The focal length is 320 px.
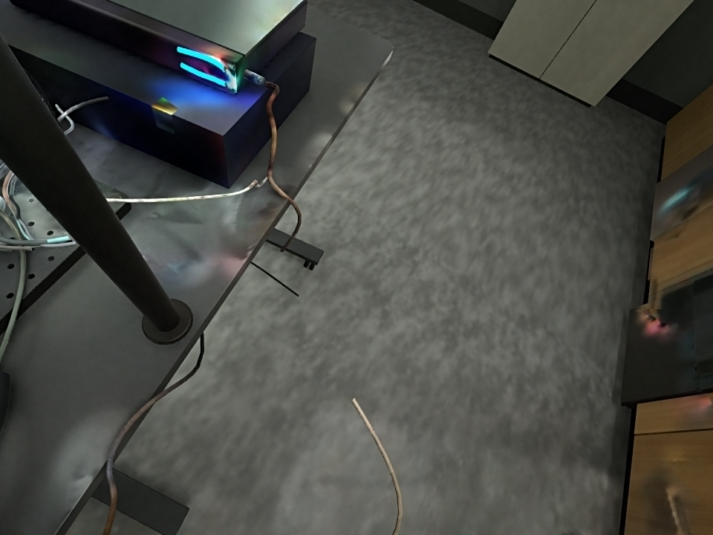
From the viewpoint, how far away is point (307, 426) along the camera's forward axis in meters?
1.09

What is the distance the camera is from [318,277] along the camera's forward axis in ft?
4.61

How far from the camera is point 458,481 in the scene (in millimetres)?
1141

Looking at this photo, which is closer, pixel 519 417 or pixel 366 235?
pixel 519 417

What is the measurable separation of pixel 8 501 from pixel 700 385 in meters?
1.72

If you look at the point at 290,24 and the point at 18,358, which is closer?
the point at 18,358

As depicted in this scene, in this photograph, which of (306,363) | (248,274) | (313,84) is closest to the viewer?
(313,84)

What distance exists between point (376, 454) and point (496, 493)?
1.404ft

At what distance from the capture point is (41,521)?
0.24m

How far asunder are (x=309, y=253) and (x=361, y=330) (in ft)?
1.26

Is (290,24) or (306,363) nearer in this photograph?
(290,24)

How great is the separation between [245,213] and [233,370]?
85.7 centimetres

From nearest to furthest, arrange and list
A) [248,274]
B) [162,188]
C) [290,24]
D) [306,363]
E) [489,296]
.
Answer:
[162,188] < [290,24] < [306,363] < [248,274] < [489,296]

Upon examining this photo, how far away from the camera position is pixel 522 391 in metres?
1.39

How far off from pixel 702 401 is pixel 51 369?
169.1 centimetres

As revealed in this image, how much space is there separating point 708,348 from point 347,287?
1.27 m

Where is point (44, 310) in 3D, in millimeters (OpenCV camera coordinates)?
(-334, 45, 311)

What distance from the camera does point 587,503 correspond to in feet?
4.02

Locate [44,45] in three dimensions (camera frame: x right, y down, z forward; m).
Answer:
(-0.403, -0.285, 0.375)

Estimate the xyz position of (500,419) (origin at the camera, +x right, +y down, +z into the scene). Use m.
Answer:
(0.531, 0.578, 1.297)

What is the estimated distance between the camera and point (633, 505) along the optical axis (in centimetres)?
113.6

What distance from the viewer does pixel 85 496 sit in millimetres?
258

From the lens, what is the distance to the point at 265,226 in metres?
0.44
